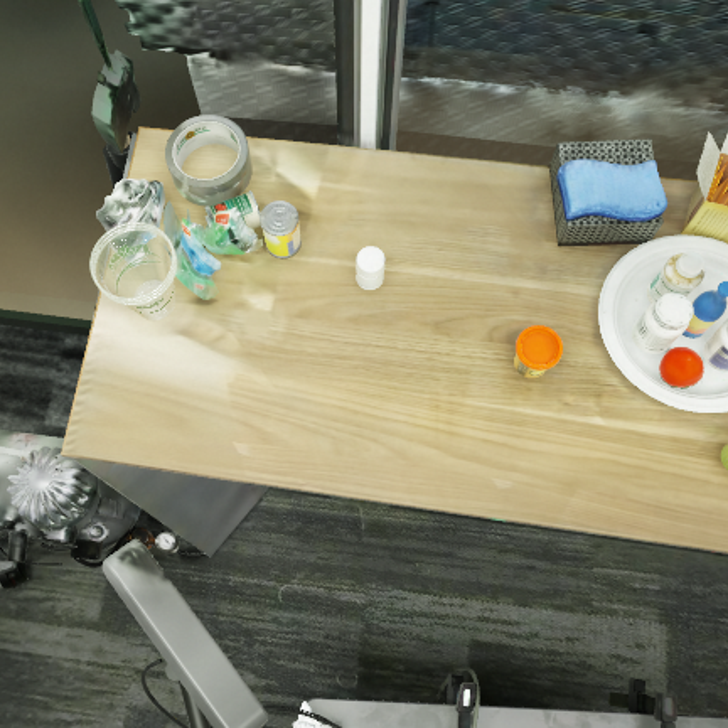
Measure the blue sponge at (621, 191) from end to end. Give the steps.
Physical size ≈ 11.4 cm
Edges: (559, 191), (663, 191)
Apparent size = 663 − 559 = 104 px
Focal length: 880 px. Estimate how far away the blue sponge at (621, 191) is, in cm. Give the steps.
Distance from the camera = focal length × physical size / apparent size = 880 × 11.4 / 104 = 96.5 cm
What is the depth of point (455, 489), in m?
0.990
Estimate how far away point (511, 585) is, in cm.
197.5
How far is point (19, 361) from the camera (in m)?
2.238
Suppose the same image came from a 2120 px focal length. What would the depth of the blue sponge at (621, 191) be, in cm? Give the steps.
Distance from the camera = focal length × physical size / apparent size = 2120 × 11.4 / 104 = 232.4 cm
